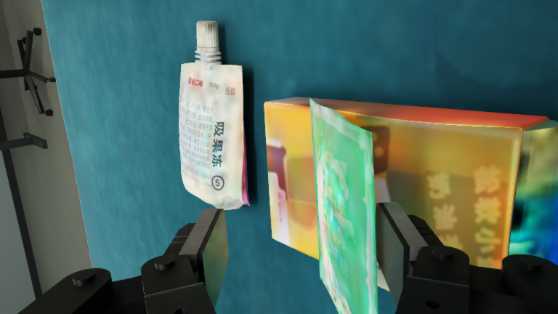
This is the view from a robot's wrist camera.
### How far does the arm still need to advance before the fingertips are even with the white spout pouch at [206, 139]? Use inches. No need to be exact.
6 inches

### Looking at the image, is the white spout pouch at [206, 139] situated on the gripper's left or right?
left

